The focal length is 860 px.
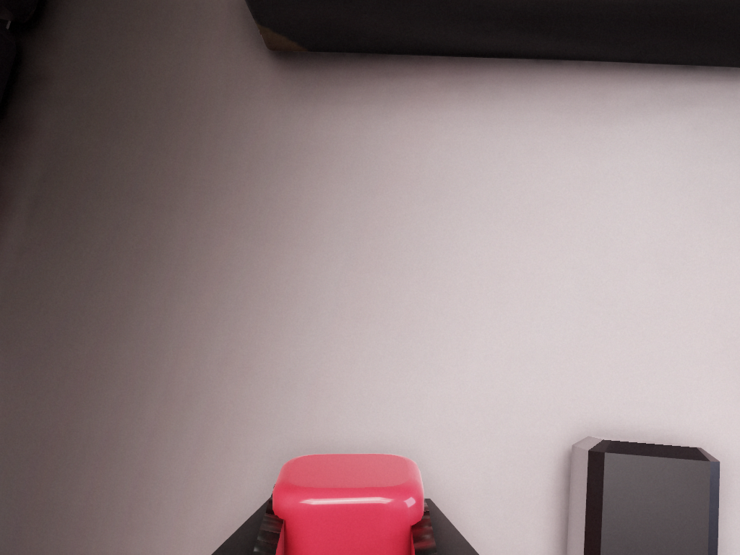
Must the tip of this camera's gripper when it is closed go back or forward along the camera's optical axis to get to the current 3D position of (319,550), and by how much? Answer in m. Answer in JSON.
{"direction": "back", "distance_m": 0.020}

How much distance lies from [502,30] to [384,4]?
23mm

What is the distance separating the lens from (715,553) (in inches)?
5.32

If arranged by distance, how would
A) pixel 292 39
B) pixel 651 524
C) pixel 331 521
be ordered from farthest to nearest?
pixel 292 39 → pixel 651 524 → pixel 331 521

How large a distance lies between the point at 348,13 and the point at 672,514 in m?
0.100

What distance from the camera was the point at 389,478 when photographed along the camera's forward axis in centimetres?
11.7

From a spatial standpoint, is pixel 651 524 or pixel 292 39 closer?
pixel 651 524

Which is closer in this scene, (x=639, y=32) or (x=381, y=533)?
(x=381, y=533)

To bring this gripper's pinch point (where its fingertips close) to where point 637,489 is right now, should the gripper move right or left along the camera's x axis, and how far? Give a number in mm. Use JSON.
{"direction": "right", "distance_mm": 45}

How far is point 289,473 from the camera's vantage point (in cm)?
11.9

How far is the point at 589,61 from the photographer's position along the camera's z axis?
0.167m

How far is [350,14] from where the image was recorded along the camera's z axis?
0.152 meters

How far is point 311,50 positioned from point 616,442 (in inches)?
3.69

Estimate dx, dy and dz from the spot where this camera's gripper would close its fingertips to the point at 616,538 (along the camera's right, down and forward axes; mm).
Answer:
(42, 5, 3)

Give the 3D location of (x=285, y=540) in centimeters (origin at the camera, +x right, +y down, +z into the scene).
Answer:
(-1.1, 3.4, 11.2)

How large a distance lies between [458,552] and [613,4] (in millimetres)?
94

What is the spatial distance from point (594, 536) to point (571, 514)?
0.015 meters

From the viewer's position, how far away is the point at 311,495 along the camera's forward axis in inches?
4.39

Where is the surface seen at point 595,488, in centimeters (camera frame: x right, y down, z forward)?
(3.6, 3.4, 13.7)

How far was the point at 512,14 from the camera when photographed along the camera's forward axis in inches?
5.84

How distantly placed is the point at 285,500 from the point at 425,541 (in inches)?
0.76

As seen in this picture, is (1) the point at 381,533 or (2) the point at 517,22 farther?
(2) the point at 517,22

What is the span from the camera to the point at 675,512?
135mm

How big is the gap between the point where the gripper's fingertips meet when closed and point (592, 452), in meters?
0.040

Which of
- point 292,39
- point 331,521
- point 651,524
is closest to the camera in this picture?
point 331,521

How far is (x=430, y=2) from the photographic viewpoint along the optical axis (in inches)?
5.69

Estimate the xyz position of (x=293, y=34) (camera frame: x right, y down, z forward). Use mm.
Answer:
(-15, -46, 163)
